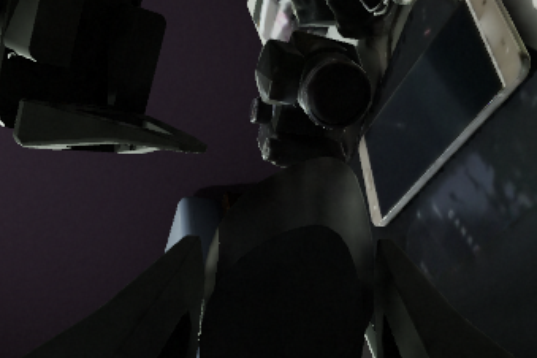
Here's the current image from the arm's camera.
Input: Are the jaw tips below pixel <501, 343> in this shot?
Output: No.
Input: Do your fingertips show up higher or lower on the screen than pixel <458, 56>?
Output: The fingertips are lower in the image.
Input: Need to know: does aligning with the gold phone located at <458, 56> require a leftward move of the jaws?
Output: No
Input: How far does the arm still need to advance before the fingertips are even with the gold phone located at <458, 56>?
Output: 20.4 centimeters in the pointing direction.
